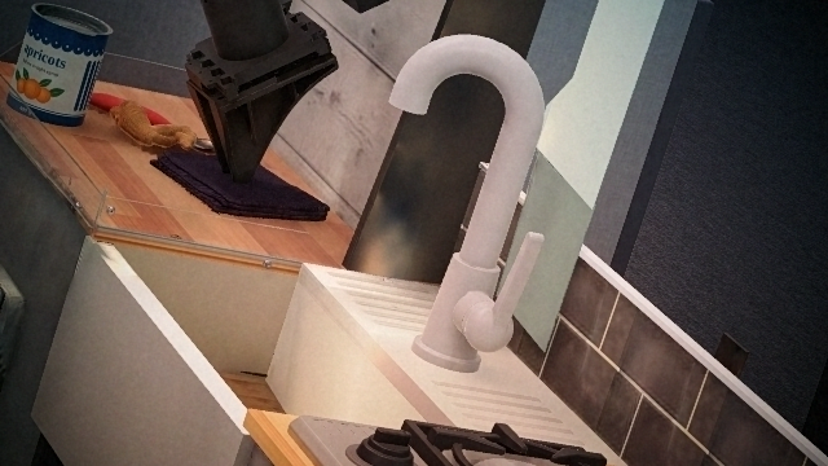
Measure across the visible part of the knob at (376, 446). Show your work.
Actual span ≈ 3.0 cm
Opposite edges: (358, 446), (408, 446)
Span in pixels = 408 - 358 = 50 px
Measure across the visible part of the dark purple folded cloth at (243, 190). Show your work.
Actual span ≈ 12.7 cm
Opposite edges: (165, 174), (329, 208)
Span in pixels = √((329 - 165)² + (208 - 174)²) = 167 px
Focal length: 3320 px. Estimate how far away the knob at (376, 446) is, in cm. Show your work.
Distance from the camera = focal length · actual span / span in pixels = 3320 · 3.0 / 50 = 199.2 cm
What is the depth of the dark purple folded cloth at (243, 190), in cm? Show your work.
Distance from the camera = focal length · actual span / span in pixels = 3320 · 12.7 / 167 = 252.5 cm
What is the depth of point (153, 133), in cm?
256.1
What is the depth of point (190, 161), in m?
2.530
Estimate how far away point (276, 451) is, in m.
2.020
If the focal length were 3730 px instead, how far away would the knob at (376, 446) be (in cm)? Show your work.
Distance from the camera = focal length · actual span / span in pixels = 3730 · 3.0 / 50 = 223.8 cm
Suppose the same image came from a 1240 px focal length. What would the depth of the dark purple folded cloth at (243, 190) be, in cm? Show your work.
Distance from the camera = focal length · actual span / span in pixels = 1240 · 12.7 / 167 = 94.3 cm
